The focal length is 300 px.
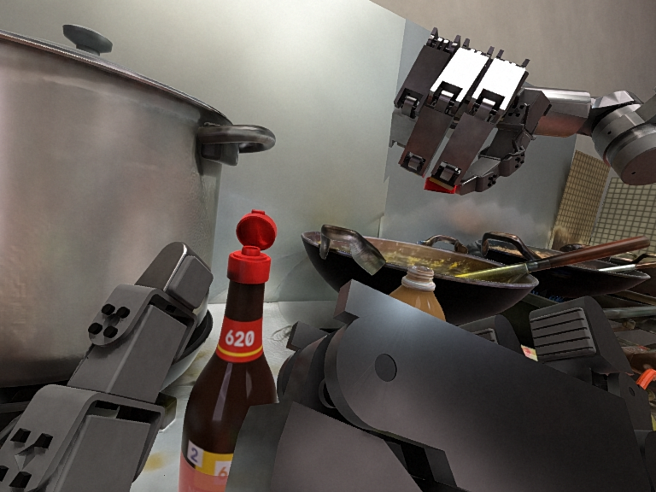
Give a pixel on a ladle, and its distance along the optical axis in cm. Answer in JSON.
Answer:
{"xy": [592, 252], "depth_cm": 58.3}

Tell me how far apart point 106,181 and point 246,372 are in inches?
8.24

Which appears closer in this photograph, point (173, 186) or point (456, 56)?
point (456, 56)

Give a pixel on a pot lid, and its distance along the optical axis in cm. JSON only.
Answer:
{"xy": [97, 43], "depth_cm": 34.4}

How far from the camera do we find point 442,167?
0.256 meters

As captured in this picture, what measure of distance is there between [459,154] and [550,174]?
4.892 ft

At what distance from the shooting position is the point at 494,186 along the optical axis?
1222 millimetres

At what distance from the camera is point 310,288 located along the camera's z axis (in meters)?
0.917

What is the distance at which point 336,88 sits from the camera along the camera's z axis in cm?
86.6

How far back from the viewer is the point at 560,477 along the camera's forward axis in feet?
0.121

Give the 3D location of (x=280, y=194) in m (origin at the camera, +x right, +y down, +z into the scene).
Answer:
(-0.133, -0.145, 0.837)

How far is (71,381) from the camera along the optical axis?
10.1 centimetres

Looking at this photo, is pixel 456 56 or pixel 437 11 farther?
pixel 437 11

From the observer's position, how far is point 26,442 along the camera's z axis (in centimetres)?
8.5

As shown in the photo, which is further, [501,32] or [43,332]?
[501,32]

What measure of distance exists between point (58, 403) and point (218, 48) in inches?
33.21

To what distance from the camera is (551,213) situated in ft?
4.690

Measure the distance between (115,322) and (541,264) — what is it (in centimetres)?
71.5

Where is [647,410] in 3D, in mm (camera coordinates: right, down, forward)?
(108, 56, 101)
